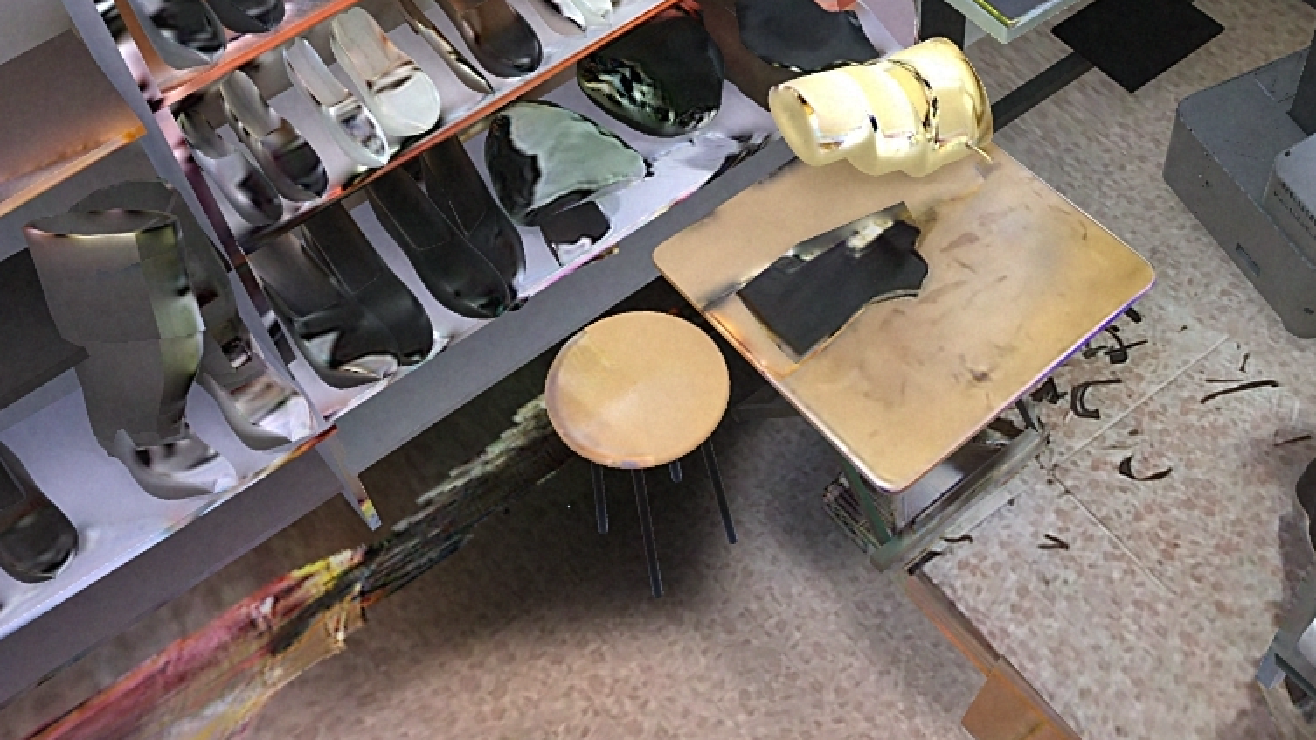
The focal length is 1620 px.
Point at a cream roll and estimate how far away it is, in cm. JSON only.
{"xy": [874, 112], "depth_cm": 254.1}
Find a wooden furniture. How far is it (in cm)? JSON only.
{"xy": [967, 317], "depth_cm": 256.9}
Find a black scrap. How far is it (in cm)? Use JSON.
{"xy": [796, 286], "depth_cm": 261.8}
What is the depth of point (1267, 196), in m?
2.995
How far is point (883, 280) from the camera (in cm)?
261.4
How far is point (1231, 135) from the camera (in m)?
3.130
